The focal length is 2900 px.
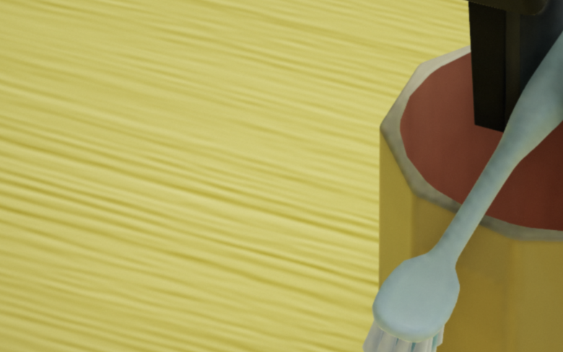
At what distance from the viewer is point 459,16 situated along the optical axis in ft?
2.73

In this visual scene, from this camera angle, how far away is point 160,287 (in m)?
0.73

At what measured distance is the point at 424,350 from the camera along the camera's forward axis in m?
0.53

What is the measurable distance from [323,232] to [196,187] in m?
0.04

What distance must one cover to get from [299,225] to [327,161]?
0.097 feet

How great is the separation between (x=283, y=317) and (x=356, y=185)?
6.0cm

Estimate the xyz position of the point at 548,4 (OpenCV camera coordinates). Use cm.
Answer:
(5.4, -3.5, 58.4)

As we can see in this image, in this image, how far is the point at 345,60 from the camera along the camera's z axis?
2.675 feet

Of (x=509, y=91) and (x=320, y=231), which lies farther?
(x=320, y=231)

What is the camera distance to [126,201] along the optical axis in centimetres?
76.1

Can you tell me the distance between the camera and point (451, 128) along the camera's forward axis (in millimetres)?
638

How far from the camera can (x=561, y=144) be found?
0.65 metres

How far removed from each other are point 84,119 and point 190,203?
0.164ft

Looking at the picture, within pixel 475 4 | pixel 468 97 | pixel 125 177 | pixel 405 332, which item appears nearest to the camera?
pixel 405 332

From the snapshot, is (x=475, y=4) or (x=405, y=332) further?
(x=475, y=4)

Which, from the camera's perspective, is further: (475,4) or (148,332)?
(148,332)

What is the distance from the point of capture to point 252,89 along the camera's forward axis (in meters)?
0.80

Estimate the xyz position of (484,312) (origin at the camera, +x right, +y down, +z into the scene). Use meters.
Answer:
(0.042, 0.028, 0.592)

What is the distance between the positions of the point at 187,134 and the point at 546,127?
228 mm

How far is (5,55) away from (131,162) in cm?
6.6

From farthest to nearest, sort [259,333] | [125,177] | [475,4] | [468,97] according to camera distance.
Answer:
1. [125,177]
2. [259,333]
3. [468,97]
4. [475,4]

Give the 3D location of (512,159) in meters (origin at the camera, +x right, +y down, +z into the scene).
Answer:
(0.045, -0.003, 0.561)

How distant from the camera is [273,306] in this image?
72.3 cm
